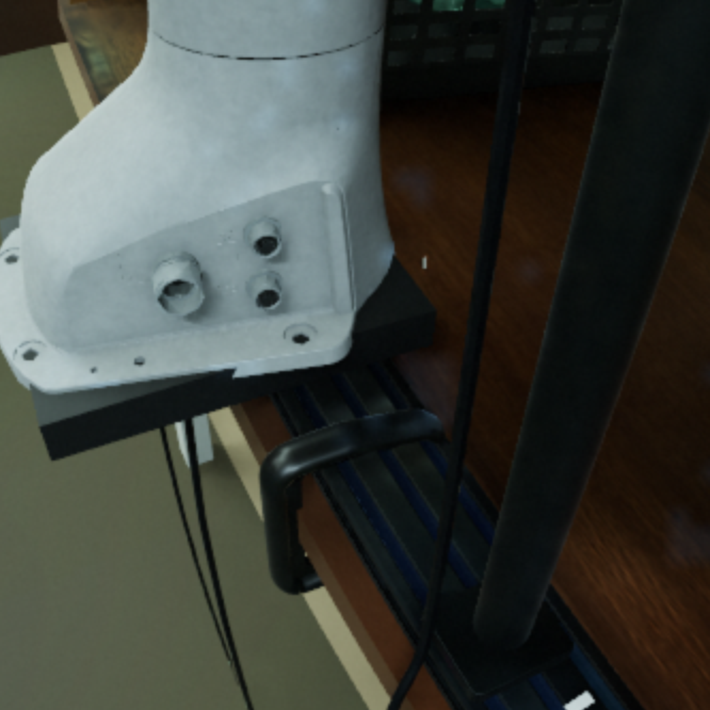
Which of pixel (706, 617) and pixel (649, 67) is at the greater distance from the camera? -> Pixel (706, 617)
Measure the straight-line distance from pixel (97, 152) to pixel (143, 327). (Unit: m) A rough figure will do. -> 0.08 m
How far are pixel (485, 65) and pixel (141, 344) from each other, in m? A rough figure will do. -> 0.41 m
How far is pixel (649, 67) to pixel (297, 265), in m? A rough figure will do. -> 0.26 m
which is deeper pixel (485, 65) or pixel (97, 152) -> Pixel (485, 65)
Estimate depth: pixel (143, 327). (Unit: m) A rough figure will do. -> 0.39 m
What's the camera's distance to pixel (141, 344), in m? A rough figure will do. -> 0.40 m
